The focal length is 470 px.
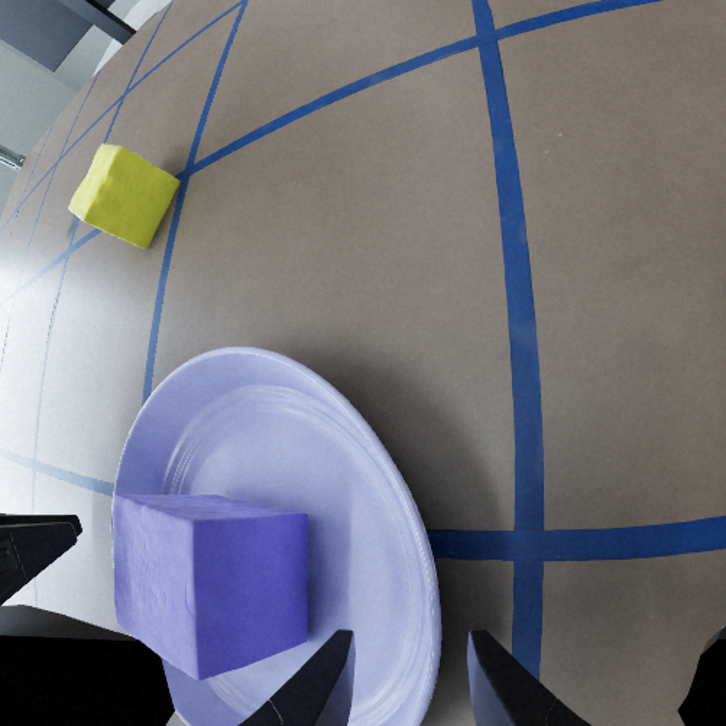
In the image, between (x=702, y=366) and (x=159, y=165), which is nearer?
(x=702, y=366)

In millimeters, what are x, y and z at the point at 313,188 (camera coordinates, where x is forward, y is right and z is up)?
(237, -28, 93)

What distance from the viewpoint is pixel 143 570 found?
153mm

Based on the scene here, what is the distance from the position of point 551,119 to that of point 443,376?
11.9 cm

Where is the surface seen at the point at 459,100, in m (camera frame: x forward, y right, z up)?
(0.196, 0.045, 0.126)

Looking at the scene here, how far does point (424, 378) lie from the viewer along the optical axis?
0.587 ft

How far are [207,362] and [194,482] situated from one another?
0.076m

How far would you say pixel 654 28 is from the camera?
0.144 meters

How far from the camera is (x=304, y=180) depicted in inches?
9.54

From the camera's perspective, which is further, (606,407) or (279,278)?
(279,278)

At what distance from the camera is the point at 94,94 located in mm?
628

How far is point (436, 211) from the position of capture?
19.1cm

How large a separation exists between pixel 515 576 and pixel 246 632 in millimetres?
99

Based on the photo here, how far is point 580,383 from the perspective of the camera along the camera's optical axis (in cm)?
14.5

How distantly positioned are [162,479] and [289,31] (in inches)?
13.22

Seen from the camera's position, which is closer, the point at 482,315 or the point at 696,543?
the point at 696,543

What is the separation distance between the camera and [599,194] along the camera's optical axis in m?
0.151
